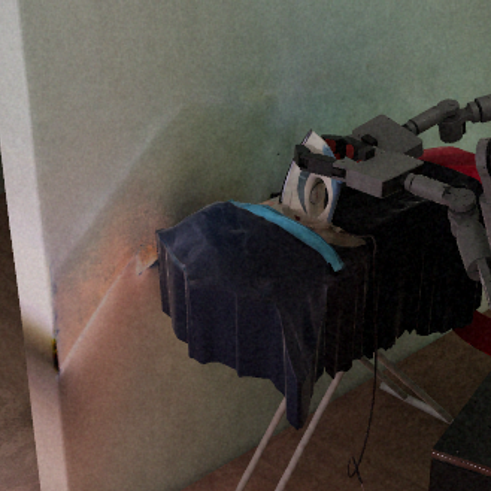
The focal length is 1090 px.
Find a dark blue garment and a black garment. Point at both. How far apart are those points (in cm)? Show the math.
Dark blue garment: at (229, 302), depth ≈ 254.5 cm
Black garment: at (355, 261), depth ≈ 268.3 cm
Gap in the image plane ≈ 30.8 cm
Depth gap = 268.3 − 254.5 = 13.8 cm
Total distance = √(gap in the image plane² + depth gap²) = √(30.8² + 13.8²) = 33.8 cm
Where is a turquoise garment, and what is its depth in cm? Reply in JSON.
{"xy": [285, 224], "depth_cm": 266.6}
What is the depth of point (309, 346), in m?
2.586
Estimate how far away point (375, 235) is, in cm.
277.1
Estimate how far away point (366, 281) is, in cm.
275.6
